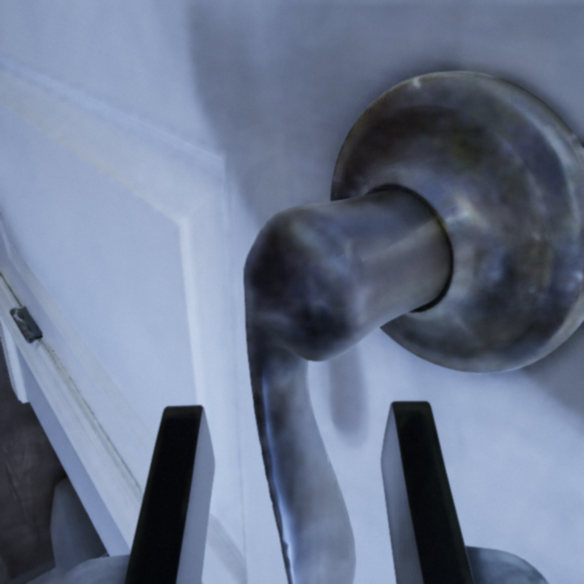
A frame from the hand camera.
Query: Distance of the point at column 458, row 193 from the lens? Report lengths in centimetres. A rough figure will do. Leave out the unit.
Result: 10
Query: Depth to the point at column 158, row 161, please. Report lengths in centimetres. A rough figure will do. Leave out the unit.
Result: 25
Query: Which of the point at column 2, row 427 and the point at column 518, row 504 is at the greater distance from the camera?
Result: point at column 2, row 427
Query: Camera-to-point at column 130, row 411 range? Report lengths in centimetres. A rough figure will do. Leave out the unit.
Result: 46
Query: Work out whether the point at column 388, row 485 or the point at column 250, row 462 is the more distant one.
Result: point at column 250, row 462
